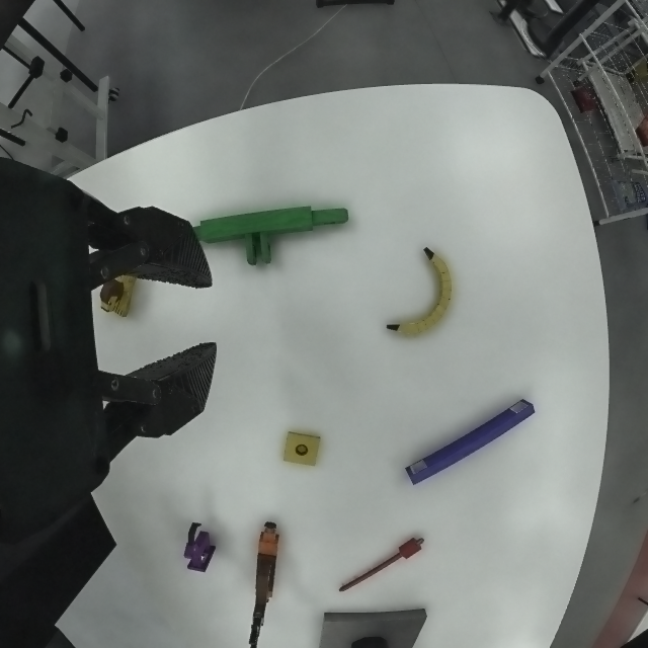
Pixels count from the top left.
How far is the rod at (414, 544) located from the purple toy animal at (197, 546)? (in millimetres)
210
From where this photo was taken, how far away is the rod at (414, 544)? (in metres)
0.274
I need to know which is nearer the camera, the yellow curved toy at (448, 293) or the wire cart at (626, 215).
yellow curved toy
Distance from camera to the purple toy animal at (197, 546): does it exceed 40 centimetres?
No.
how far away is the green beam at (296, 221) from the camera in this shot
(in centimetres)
24.5
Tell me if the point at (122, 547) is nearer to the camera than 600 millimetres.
Yes.
